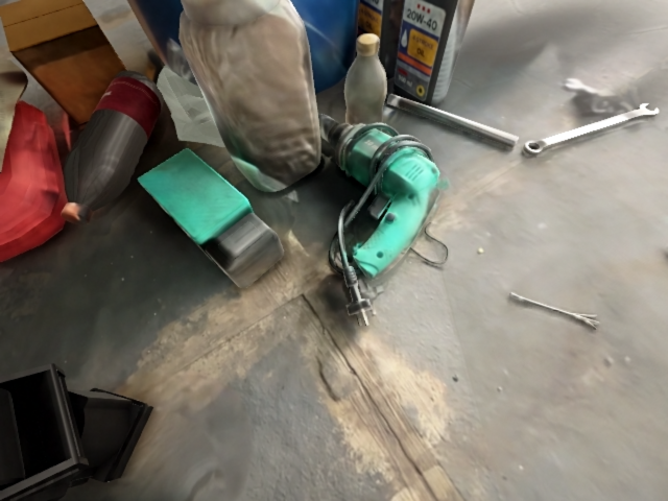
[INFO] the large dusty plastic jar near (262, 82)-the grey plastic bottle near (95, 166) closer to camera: The large dusty plastic jar.
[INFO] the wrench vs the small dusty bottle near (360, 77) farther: The wrench.
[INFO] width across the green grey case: 8 centimeters.
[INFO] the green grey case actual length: 20 centimeters.
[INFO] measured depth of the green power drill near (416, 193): 37 centimeters.
